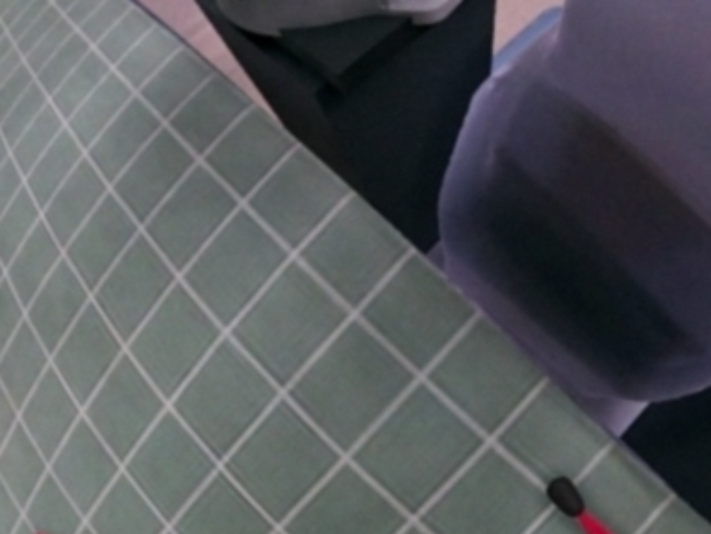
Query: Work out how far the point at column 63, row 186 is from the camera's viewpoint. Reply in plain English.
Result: The camera sees the point at column 63, row 186 at a depth of 26.7 cm.
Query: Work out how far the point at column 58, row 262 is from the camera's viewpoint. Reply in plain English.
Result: The camera sees the point at column 58, row 262 at a depth of 25.5 cm.
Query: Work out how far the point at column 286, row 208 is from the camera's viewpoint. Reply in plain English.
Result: The camera sees the point at column 286, row 208 at a depth of 22.6 cm.
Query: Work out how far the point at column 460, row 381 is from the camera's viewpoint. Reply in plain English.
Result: The camera sees the point at column 460, row 381 at a depth of 19.1 cm.
